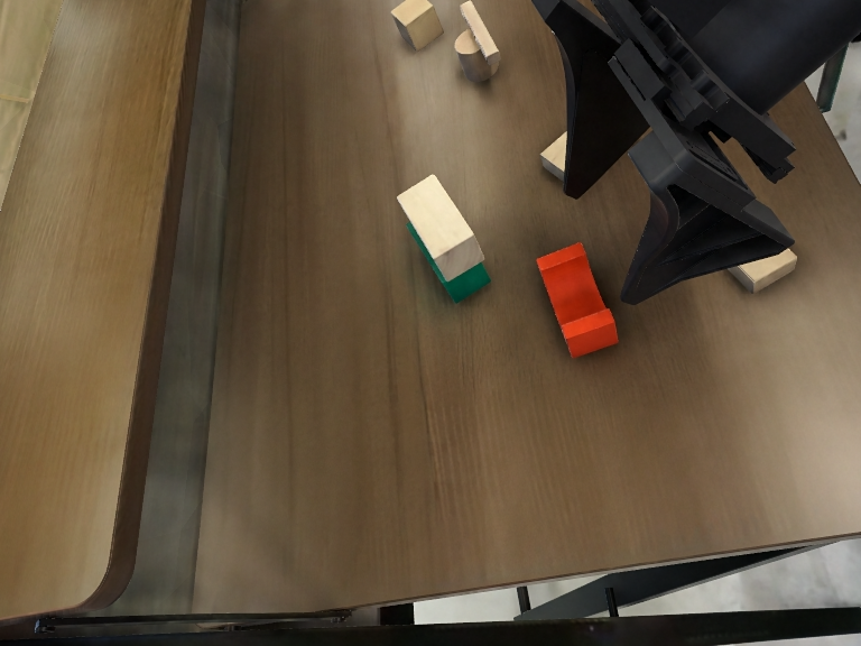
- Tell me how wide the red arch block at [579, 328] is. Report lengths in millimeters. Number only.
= 29
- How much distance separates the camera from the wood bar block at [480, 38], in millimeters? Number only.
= 497
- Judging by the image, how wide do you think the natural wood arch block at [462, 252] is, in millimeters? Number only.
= 29
